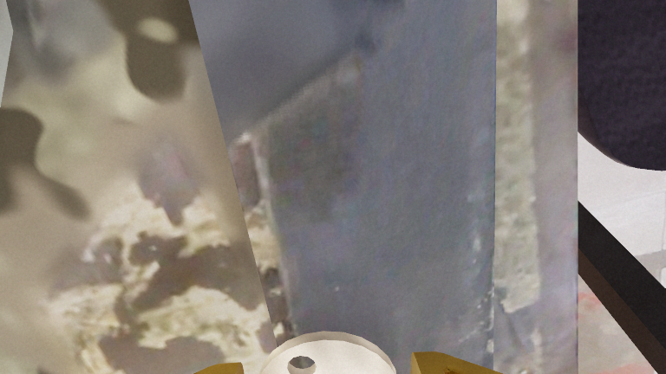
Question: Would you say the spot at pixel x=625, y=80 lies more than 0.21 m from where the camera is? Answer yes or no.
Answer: Yes.

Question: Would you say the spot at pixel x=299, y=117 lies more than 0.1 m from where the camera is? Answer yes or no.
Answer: No.

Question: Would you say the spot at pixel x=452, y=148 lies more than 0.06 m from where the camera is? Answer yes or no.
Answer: Yes.

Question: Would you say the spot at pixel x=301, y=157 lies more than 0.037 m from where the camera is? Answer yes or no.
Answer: Yes.

